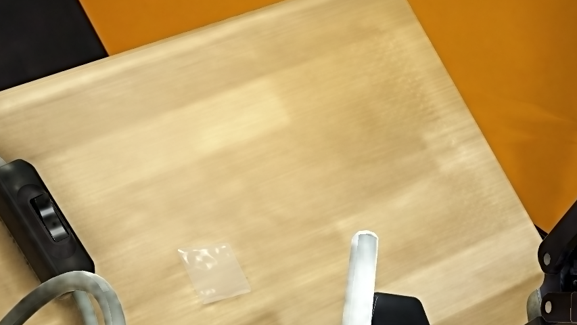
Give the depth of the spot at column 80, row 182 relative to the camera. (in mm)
926
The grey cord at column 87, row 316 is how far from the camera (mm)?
886
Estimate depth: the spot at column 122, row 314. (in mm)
578
